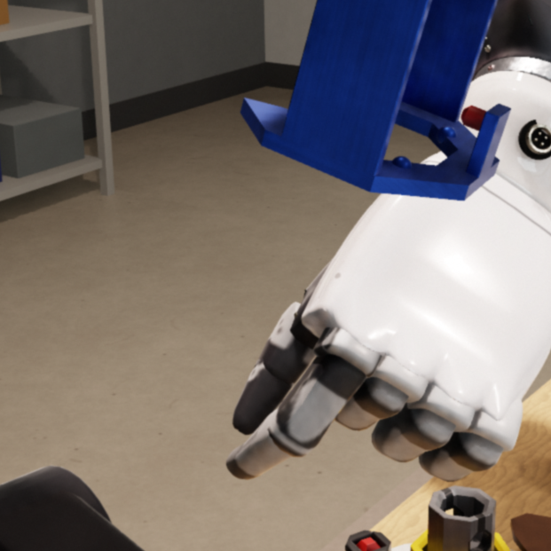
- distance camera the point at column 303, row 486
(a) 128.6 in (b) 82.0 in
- b
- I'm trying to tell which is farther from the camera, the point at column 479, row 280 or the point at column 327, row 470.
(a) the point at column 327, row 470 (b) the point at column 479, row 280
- a
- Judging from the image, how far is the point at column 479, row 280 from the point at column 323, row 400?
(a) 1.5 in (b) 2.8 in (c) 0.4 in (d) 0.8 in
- b
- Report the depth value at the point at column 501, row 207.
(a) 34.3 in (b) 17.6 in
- b
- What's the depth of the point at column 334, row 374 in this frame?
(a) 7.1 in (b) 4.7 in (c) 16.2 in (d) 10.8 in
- c
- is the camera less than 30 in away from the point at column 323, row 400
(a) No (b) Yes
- b
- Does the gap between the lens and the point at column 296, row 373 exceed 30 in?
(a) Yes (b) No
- b
